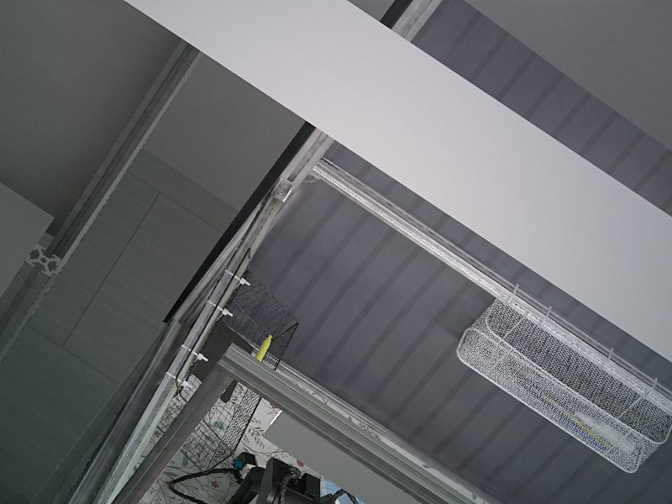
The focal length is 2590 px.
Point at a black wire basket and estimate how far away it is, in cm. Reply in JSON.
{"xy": [226, 312], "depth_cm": 442.1}
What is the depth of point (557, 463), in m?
4.936
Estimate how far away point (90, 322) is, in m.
5.843
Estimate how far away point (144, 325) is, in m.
5.915
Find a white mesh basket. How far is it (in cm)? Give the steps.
Location: (553, 382)
Endpoints: (544, 417), (590, 349)
Span in the image = sqrt((590 - 544)^2 + (417 - 349)^2) = 82 px
Actual span ≈ 15.0 cm
Distance = focal length * actual span / span in the image = 2590 * 15.0 / 82 = 473.8 cm
